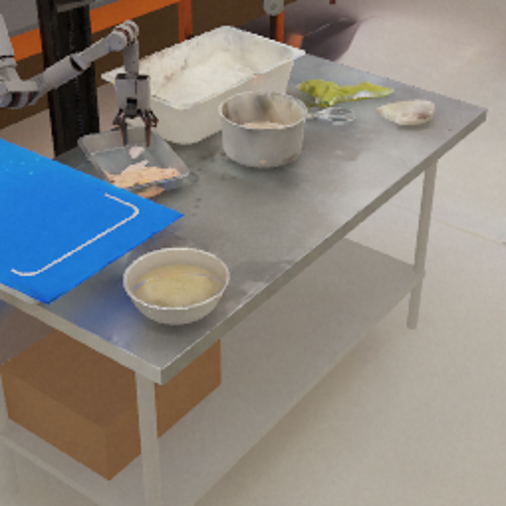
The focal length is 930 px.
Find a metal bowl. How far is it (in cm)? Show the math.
Pixel: (193, 282)
Endpoints: (123, 286), (225, 286)
Size in the image = 225 - 123 = 102 px
Actual size: about 21.2 cm
Depth = focal length * actual size / size in the image = 930 * 21.2 / 102 = 193.3 cm
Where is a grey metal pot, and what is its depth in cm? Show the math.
Pixel: (274, 147)
Endpoints: (222, 128), (303, 128)
Size in the image = 303 - 222 = 81 px
Actual size: about 21.6 cm
Depth = focal length * actual size / size in the image = 930 * 21.6 / 81 = 248.0 cm
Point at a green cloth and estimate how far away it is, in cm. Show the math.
Pixel: (336, 94)
Endpoints: (305, 93), (392, 93)
Size in the image = 392 - 305 = 87 px
Actual size: about 27.3 cm
Depth = focal length * actual size / size in the image = 930 * 27.3 / 87 = 291.8 cm
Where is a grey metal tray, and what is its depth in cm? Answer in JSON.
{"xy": [96, 145], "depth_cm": 250.9}
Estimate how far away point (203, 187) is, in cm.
239.7
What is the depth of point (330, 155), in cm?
258.1
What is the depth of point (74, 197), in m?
2.134
